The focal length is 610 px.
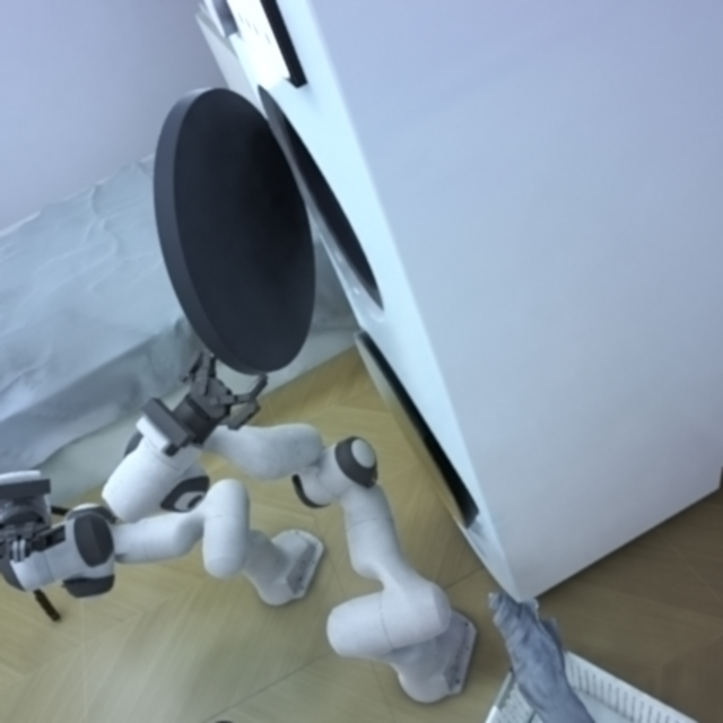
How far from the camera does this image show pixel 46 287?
7.966 ft

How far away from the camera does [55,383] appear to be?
1968 mm

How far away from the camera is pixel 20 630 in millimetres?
1956

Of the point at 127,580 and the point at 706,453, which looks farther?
the point at 127,580

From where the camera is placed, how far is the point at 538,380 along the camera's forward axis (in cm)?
98.5

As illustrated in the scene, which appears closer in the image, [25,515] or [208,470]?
[25,515]

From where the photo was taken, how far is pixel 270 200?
104.7 centimetres

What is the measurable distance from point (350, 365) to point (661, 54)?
1.660 m

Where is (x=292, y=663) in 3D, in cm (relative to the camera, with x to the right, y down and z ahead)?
(-18.2, 79.1, 160.7)

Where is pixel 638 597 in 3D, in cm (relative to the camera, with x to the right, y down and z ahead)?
(65.4, 55.6, 144.9)

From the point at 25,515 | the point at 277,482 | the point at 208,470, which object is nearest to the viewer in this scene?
the point at 25,515

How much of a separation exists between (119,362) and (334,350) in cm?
76.3

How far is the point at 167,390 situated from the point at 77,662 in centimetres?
86.3

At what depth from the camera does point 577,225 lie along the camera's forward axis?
0.816 meters

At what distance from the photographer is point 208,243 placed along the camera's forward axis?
2.795ft

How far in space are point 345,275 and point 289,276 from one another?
12.6cm

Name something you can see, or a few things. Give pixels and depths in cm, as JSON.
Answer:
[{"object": "blue-gray cloth", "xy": [537, 643], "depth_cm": 119.7}, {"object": "washing machine door", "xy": [252, 318], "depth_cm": 95.1}, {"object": "white plastic basket", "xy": [590, 668], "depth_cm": 119.5}]

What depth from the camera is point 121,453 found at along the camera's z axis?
223.6 centimetres
